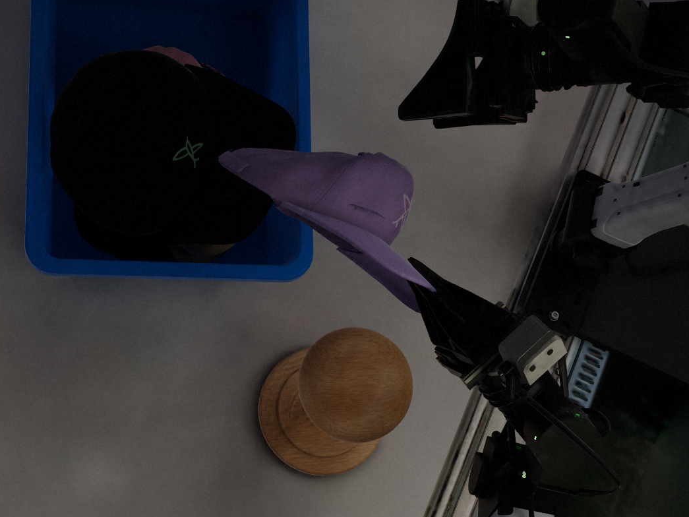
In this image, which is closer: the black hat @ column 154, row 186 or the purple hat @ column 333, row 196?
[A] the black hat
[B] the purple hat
B
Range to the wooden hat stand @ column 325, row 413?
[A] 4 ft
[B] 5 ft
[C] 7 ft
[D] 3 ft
B
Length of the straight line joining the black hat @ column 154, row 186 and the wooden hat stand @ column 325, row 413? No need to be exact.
1 ft
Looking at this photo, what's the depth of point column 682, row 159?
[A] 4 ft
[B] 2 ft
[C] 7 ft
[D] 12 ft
C
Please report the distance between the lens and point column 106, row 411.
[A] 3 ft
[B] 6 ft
B
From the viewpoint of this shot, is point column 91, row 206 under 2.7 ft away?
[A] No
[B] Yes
A
